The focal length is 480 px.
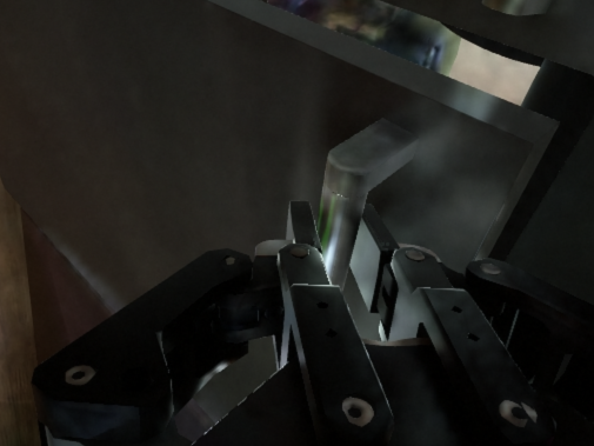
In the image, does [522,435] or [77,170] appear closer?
[522,435]

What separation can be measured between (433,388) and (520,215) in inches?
9.69

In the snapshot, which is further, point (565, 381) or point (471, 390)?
point (565, 381)

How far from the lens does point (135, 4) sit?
0.223m

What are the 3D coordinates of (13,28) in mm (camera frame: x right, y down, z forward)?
(-218, -149, 351)

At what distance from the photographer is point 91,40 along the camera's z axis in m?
0.273

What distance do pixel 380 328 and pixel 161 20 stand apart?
16.9cm

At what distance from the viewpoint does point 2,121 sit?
1.654ft

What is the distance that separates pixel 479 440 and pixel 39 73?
0.391 metres

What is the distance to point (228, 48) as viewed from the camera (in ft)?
0.632

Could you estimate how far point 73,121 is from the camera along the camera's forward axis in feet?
1.163

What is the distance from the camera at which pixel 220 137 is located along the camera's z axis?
0.227m

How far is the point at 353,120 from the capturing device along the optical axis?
16.6 cm

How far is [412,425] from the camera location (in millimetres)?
81

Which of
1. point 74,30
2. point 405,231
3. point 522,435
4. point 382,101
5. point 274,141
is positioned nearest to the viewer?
point 522,435

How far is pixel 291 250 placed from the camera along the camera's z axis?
0.415 ft

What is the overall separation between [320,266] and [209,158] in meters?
0.140

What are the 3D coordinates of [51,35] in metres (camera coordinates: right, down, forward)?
(-0.165, -0.126, 0.309)

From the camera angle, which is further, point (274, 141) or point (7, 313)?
point (7, 313)

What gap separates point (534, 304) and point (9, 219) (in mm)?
905

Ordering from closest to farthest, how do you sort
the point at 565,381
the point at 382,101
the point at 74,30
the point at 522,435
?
the point at 522,435 → the point at 565,381 → the point at 382,101 → the point at 74,30

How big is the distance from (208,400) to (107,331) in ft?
1.265

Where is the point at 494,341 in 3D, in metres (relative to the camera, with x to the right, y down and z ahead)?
(0.037, 0.022, 0.093)
